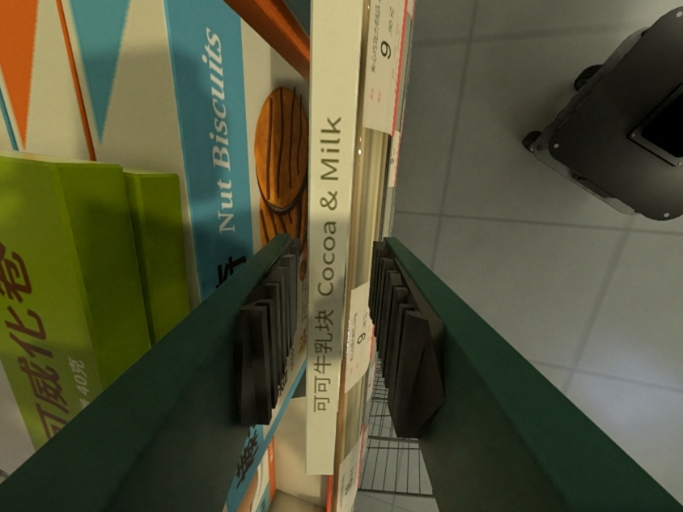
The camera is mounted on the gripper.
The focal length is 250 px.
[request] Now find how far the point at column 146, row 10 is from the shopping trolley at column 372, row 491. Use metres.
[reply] 1.281
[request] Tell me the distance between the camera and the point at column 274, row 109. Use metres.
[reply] 0.083
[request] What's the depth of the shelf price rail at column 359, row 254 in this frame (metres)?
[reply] 0.156
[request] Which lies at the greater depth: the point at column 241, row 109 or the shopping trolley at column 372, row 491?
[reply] shopping trolley at column 372, row 491
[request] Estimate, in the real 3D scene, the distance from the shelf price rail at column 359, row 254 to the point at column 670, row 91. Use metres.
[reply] 1.227
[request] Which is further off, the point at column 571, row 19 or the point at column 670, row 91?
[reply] point at column 571, row 19
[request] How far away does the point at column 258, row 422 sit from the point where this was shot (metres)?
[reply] 0.044
